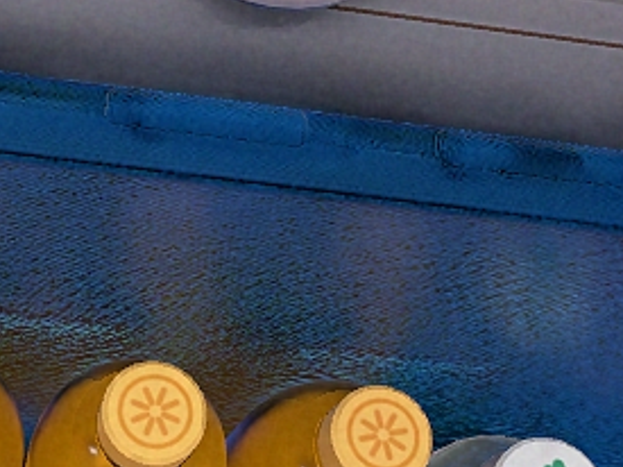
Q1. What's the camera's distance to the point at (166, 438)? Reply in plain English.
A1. The camera is separated from the point at (166, 438) by 34.2 centimeters.

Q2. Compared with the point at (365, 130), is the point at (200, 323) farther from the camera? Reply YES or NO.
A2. YES.

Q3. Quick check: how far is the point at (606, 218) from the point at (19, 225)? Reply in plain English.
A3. The distance of the point at (606, 218) from the point at (19, 225) is about 14.5 centimeters.

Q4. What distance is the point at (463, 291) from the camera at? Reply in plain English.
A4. The range from the camera to the point at (463, 291) is 34.7 centimeters.

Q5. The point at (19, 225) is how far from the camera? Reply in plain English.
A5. The photo places the point at (19, 225) at a depth of 31.1 centimeters.

